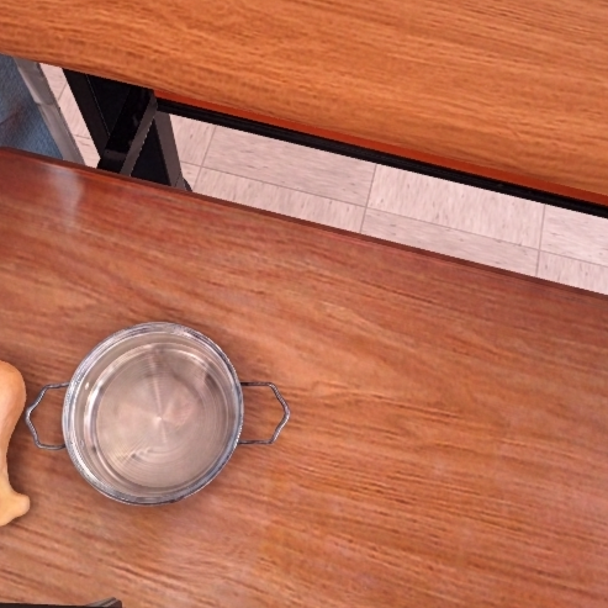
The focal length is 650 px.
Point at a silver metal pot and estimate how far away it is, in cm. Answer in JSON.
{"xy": [168, 408], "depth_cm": 38.5}
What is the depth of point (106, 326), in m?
0.41
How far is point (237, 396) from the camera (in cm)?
36.2
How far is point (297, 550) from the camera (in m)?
0.36
